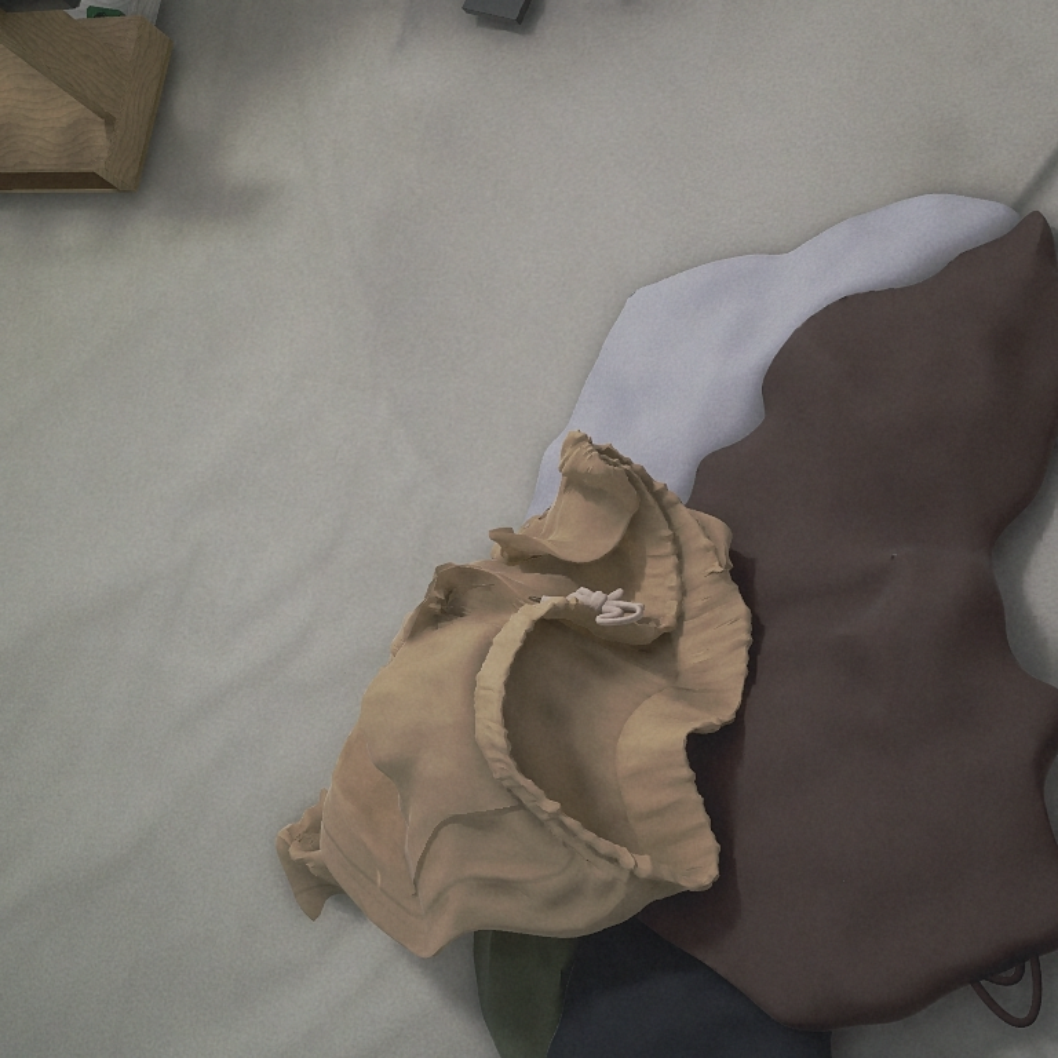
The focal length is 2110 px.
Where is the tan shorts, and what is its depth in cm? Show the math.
Position in the image: (518, 666)
Endpoints: (441, 951), (699, 511)
Size in pixels = √((699 − 441)² + (951 − 511)²) = 510 px
True size ≈ 25.4 cm
Distance from the camera = focal length × true size / size in pixels = 2110 × 25.4 / 510 = 105.1 cm
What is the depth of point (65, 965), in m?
1.254
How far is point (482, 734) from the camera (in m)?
1.011
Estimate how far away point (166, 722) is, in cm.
126.8
